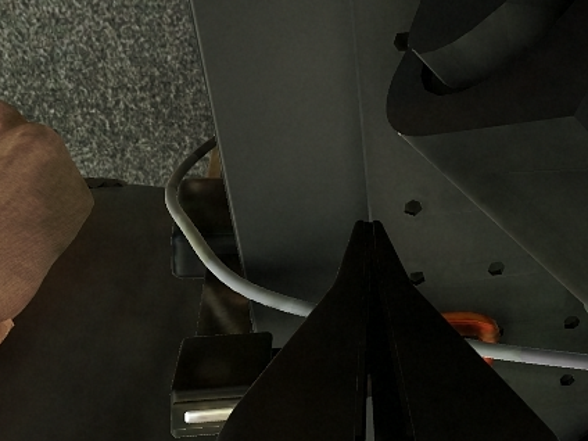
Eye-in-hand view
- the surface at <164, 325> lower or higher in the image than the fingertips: lower
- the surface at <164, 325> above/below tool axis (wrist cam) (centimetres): down: 16.9
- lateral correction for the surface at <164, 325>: left
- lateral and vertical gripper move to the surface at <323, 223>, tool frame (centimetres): left: 1.2 / down: 2.3
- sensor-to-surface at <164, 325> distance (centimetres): 43.2
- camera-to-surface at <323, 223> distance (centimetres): 23.1
